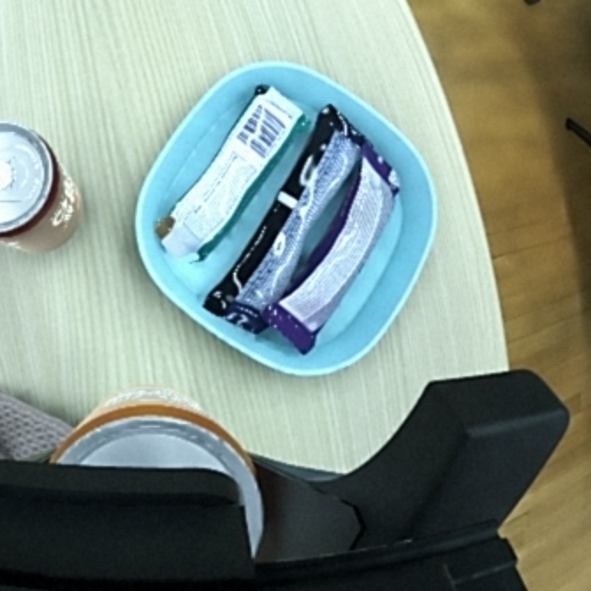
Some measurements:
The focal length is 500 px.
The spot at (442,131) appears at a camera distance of 37.9 cm.
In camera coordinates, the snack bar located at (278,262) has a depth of 30.8 cm.
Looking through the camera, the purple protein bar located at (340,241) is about 31.7 cm away.
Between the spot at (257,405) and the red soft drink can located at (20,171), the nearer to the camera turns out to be the red soft drink can located at (20,171).
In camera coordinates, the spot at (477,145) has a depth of 122.7 cm.
